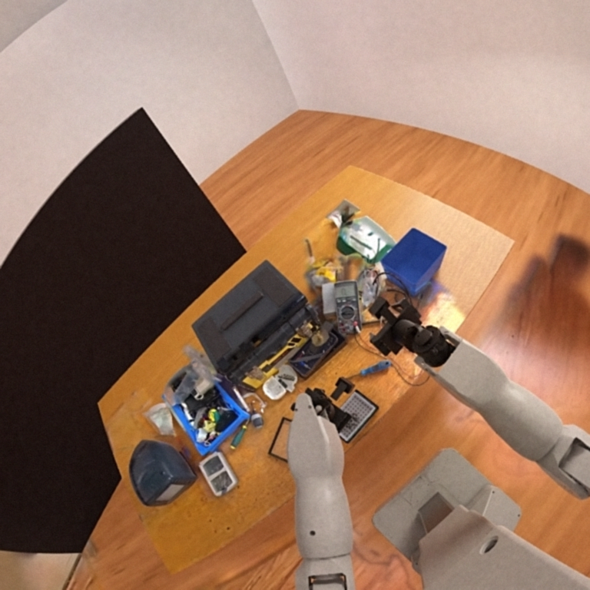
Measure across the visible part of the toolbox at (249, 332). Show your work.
Real span ≈ 35.0 cm
Opposite edges: (213, 365), (299, 290)
Span in the image = √((299 - 213)² + (365 - 290)²) = 114 px
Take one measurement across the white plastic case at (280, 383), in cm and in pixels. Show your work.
Real span ≈ 12.6 cm
Opposite edges: (268, 396), (294, 371)
Span in the image = √((294 - 268)² + (396 - 371)²) = 36 px
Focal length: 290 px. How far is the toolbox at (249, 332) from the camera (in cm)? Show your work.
Distance from the camera = focal length × real span / span in the image = 290 × 35.0 / 114 = 89.0 cm
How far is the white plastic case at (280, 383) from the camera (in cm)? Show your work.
Distance from the camera = focal length × real span / span in the image = 290 × 12.6 / 36 = 101.5 cm
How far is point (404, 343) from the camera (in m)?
0.581
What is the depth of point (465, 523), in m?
0.429
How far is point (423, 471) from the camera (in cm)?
102.4
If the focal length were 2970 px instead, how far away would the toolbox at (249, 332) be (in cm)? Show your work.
Distance from the camera = focal length × real span / span in the image = 2970 × 35.0 / 114 = 911.8 cm
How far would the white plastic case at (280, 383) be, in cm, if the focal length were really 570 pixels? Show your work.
Distance from the camera = focal length × real span / span in the image = 570 × 12.6 / 36 = 199.5 cm
